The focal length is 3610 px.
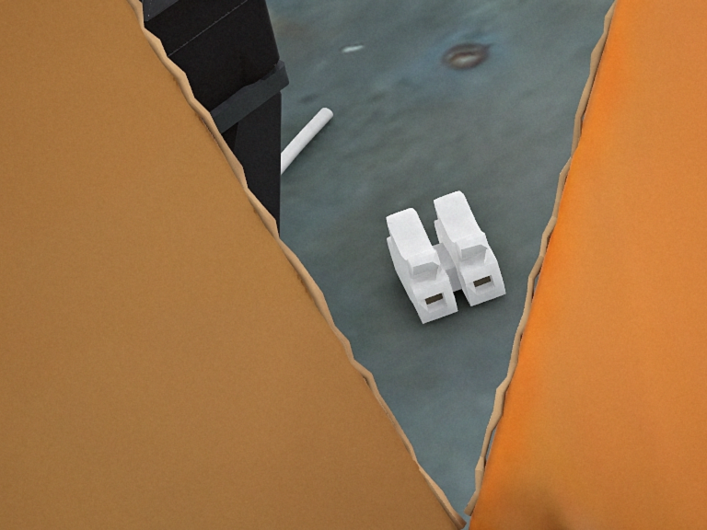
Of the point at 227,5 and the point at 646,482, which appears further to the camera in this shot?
the point at 227,5

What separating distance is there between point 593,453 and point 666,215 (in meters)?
0.03

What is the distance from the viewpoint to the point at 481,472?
385 mm

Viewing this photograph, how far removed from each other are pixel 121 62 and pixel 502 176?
0.36m

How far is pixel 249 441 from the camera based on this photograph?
0.37 meters

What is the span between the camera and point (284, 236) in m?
0.72

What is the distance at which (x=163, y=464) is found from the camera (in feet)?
1.20

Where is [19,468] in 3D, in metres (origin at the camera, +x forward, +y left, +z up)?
(0.357, 0.033, -0.020)

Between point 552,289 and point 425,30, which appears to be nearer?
point 552,289

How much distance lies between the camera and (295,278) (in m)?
0.38

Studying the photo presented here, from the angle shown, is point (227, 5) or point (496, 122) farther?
point (496, 122)

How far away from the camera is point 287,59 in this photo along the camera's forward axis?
2.514ft

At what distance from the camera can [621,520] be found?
0.37 metres

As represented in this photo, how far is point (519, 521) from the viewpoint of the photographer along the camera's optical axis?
15.01 inches

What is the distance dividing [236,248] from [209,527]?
0.03 meters

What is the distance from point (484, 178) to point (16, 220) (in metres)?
0.36

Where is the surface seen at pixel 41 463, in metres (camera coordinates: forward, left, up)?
(0.358, 0.031, -0.020)
